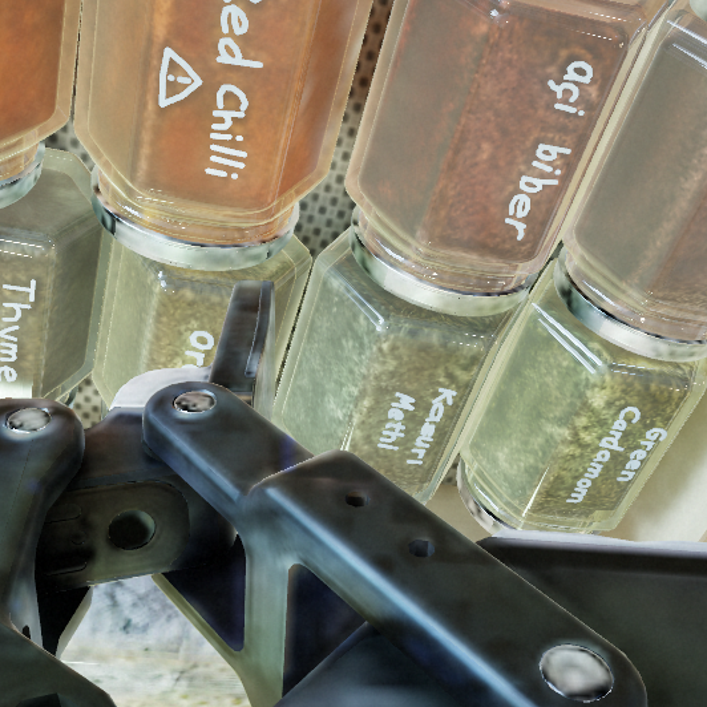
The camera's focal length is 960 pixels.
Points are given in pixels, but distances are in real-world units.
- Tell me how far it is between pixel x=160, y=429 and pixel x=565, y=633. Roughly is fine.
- 5 centimeters
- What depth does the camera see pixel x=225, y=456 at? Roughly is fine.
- 10 centimeters
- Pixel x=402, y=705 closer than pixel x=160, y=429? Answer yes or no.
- Yes
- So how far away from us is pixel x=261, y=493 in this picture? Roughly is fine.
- 10 centimeters
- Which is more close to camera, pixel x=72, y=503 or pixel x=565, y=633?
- Pixel x=565, y=633
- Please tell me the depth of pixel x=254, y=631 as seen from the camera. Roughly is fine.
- 10 centimeters
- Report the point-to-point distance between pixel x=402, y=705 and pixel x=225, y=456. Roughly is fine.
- 4 centimeters
